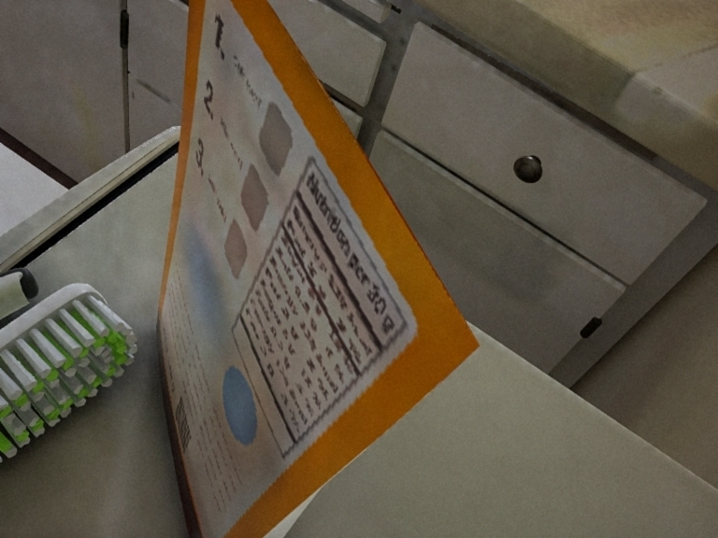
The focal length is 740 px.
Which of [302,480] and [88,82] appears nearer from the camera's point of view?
[302,480]

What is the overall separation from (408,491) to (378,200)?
0.622ft

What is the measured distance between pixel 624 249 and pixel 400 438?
65.4 cm

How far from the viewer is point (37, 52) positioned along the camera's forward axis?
4.468 feet

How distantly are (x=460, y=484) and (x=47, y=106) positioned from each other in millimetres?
1379

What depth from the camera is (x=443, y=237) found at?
1068mm

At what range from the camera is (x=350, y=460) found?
195 millimetres

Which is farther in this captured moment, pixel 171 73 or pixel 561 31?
pixel 171 73

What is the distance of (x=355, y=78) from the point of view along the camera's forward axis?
3.191 ft

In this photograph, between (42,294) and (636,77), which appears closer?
(42,294)

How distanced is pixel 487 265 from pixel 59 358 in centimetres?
83.2

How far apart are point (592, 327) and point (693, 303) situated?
197 mm

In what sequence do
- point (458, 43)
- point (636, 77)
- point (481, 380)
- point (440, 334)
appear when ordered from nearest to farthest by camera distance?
point (440, 334), point (481, 380), point (636, 77), point (458, 43)

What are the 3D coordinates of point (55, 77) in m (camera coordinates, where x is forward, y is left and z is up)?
(1.380, 0.564, 0.357)

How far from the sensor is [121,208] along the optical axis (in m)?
0.372

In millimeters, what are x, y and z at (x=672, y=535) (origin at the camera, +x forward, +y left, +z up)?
(334, -141, -120)

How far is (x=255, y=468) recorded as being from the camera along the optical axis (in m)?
0.236

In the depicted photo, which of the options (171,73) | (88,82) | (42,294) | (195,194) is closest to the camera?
(195,194)

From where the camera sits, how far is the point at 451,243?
1.067 meters

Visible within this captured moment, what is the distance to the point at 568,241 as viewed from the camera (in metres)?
0.944

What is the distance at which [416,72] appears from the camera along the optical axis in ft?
2.989

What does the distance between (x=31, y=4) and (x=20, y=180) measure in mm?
683

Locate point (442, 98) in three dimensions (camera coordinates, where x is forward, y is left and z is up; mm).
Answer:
(914, -103, 210)
